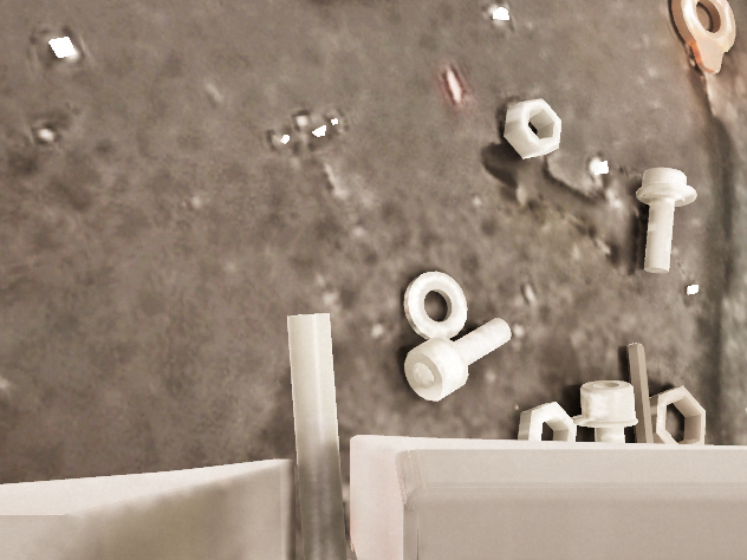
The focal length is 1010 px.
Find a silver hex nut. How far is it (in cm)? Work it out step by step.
Position in the image: (531, 145)
Opposite edges: (504, 133), (561, 123)
Size in the image = √((561 - 504)² + (133 - 123)²) = 58 px
Real size ≈ 1.2 cm
Depth = focal length · real size / size in the image = 1010 · 1.2 / 58 = 20.9 cm
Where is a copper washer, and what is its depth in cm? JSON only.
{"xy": [707, 50], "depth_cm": 23.3}
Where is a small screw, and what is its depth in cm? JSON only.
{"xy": [616, 414], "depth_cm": 18.2}
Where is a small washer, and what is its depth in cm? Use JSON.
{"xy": [448, 331], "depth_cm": 17.9}
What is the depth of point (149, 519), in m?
0.052
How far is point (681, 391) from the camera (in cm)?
19.9
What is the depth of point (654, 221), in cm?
20.7
